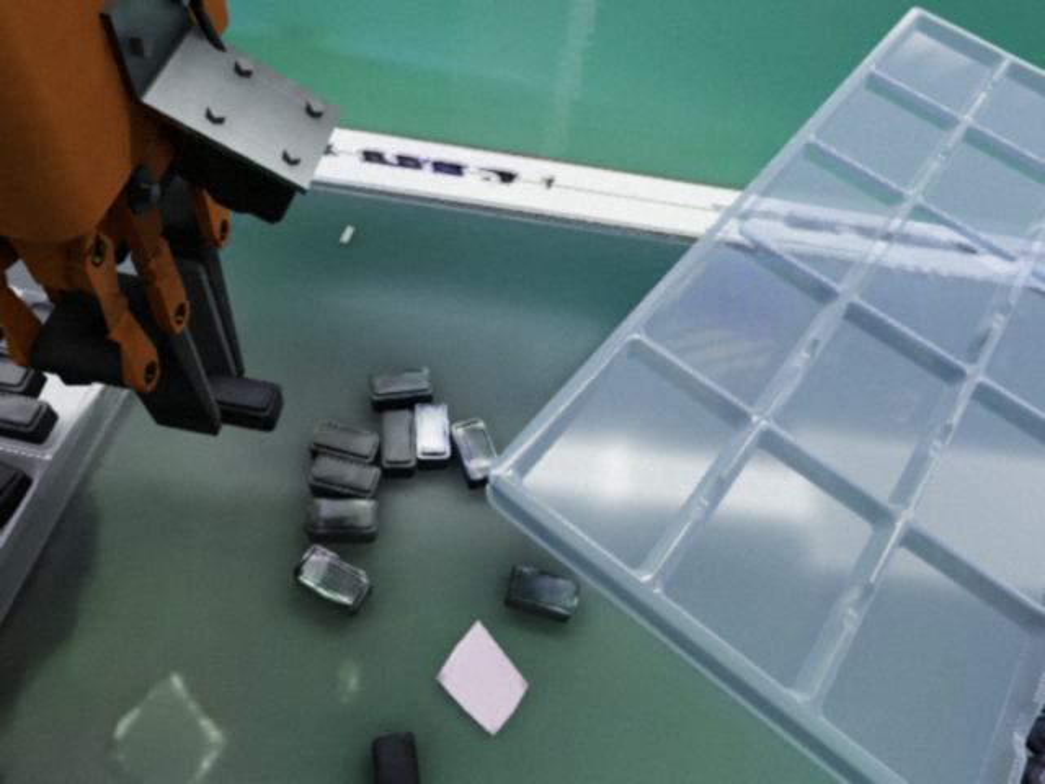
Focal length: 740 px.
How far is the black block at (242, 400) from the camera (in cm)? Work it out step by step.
Real span ≈ 1.7 cm
Edges: (238, 425), (246, 377)
Span in the image = sqrt((246 - 238)^2 + (425 - 377)^2) = 49 px
Depth = focal length * real span / span in the image = 740 * 1.7 / 49 = 25.7 cm
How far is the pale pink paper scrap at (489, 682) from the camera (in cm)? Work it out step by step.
Real span ≈ 3.1 cm
Edges: (455, 648), (515, 708)
Span in the image = sqrt((515 - 455)^2 + (708 - 648)^2) = 85 px
Depth = focal length * real span / span in the image = 740 * 3.1 / 85 = 27.0 cm
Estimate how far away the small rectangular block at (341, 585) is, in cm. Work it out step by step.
Real span ≈ 2.8 cm
Edges: (300, 560), (365, 600)
Span in the image = sqrt((365 - 300)^2 + (600 - 560)^2) = 76 px
Depth = focal length * real span / span in the image = 740 * 2.8 / 76 = 27.3 cm
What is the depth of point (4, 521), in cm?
27.2
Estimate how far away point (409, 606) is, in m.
0.284
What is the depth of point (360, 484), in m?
0.293
